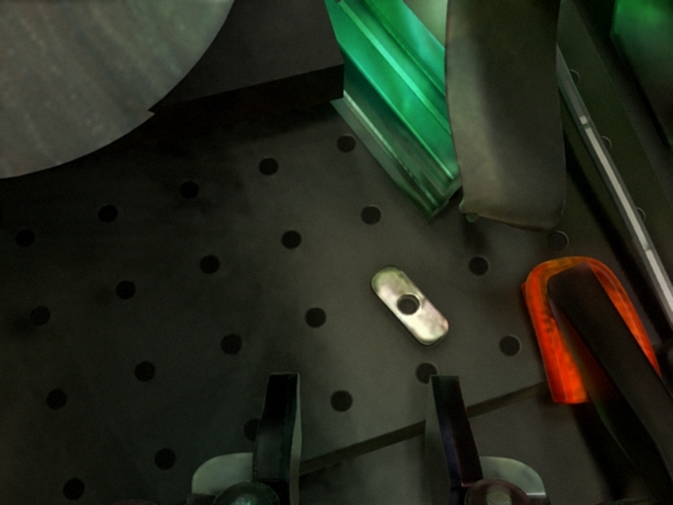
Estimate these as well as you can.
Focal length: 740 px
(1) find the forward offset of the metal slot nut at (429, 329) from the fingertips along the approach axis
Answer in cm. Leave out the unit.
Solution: 3.7
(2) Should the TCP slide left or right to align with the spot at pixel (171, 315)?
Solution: left
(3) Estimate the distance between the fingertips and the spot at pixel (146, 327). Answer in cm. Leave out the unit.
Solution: 7.5
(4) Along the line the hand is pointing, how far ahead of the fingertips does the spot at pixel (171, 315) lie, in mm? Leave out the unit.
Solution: 45
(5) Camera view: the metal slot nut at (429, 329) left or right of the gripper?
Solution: right
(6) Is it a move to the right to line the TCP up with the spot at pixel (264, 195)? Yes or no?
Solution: No
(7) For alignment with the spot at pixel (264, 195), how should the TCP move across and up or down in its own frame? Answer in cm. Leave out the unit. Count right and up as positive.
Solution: (-2.8, 2.9)
